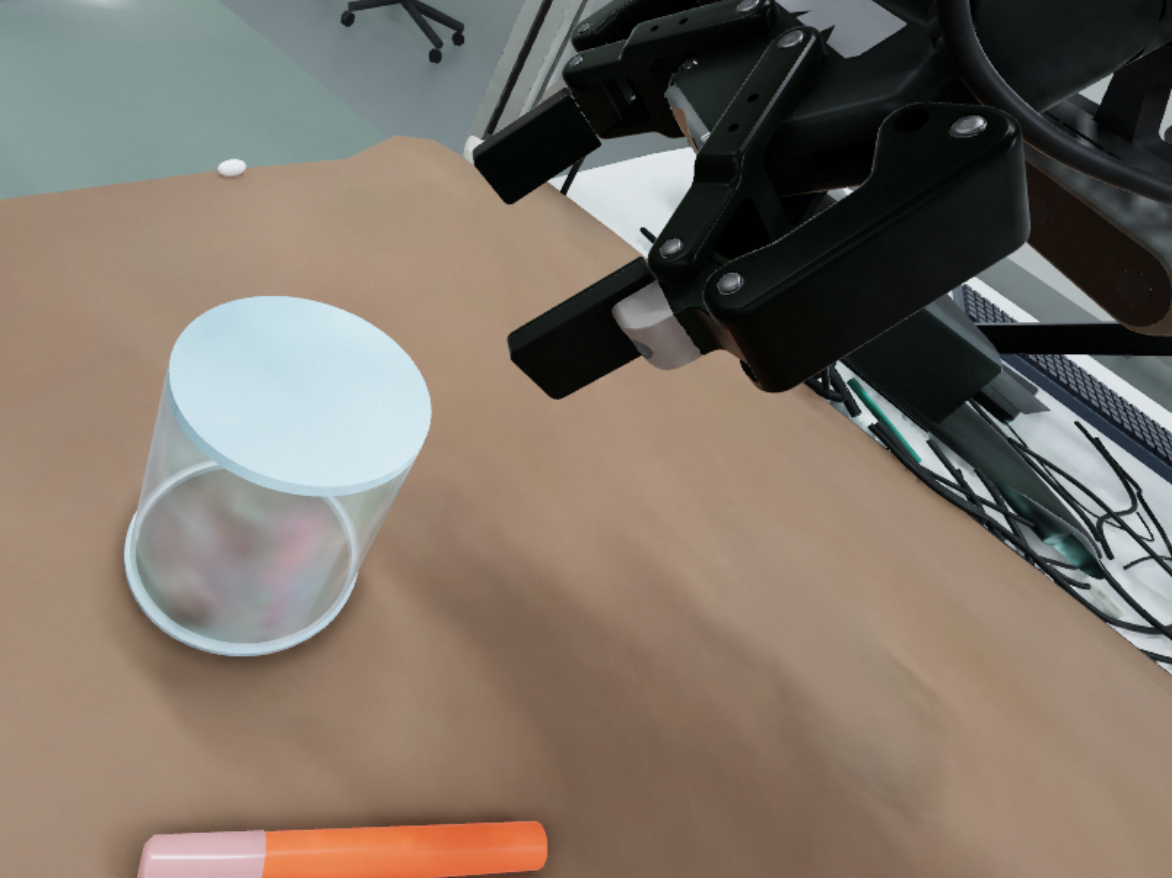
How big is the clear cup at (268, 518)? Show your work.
Actual span ~ 12.8 cm
Edge pixels: (235, 656), (321, 303)
Span in the image = sqrt((321 - 235)**2 + (656 - 303)**2) = 363 px
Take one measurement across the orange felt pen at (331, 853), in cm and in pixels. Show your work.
Actual span ~ 12.4 cm
Edge pixels: (138, 868), (547, 838)
Span in the image = sqrt((547 - 138)**2 + (868 - 838)**2) = 410 px
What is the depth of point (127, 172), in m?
1.588
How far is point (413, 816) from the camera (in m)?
0.241
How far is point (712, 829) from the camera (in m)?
0.284
